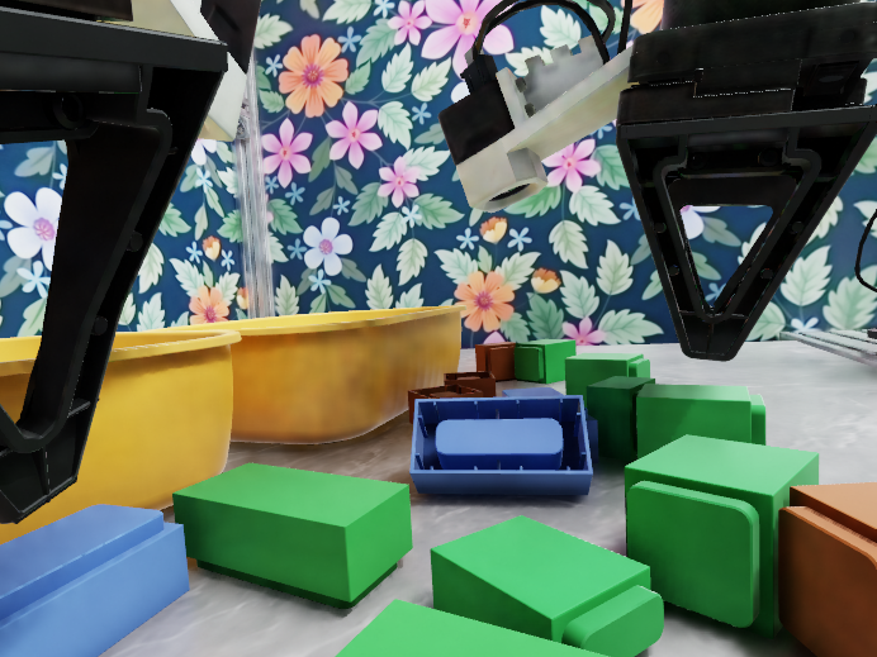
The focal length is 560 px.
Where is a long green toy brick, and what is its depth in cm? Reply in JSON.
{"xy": [273, 517], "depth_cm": 14.6}
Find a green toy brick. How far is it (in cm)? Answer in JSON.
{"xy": [532, 366], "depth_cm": 44.6}
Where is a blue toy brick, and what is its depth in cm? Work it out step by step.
Location: (539, 450)
Endpoints: (412, 444), (589, 444)
Size in pixels = 589 − 412 = 177 px
True size ≈ 6.5 cm
Distance = focal length × true size ÷ size in pixels = 560 × 6.5 ÷ 177 = 20.6 cm
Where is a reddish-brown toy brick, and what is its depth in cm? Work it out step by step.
Location: (503, 370)
Endpoints: (476, 362), (514, 361)
Size in pixels = √((514 − 476)² + (362 − 361)²) = 38 px
True size ≈ 3.2 cm
Distance = focal length × true size ÷ size in pixels = 560 × 3.2 ÷ 38 = 47.2 cm
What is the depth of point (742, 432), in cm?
20.4
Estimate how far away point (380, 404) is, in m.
0.308
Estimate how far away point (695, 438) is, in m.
0.159
